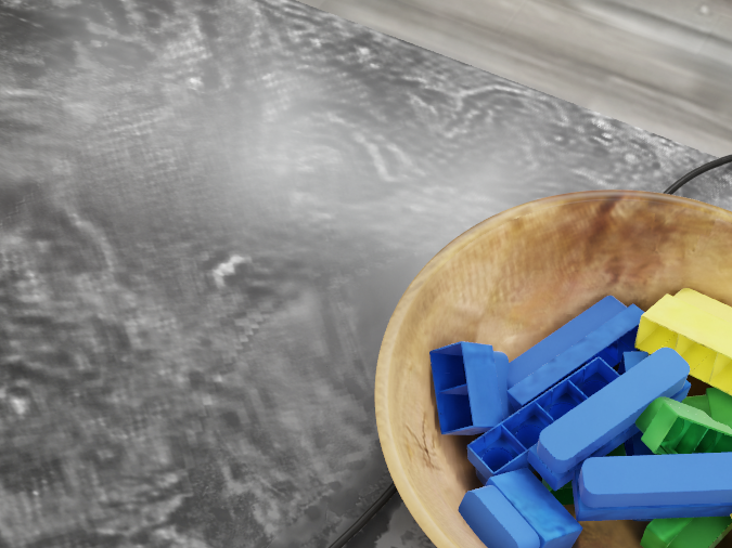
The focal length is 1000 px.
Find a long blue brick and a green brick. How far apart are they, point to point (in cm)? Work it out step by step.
Long blue brick: at (589, 425), depth ≈ 68.5 cm
Green brick: at (681, 542), depth ≈ 68.4 cm
Difference across the image ≈ 10.2 cm
Depth difference = 68.5 − 68.4 = 0.1 cm
Straight-line distance = √(difference across the image² + depth difference²) = √(10.2² + 0.1²) = 10.2 cm
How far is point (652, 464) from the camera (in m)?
0.669
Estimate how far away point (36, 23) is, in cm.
101.3
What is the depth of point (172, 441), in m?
0.776
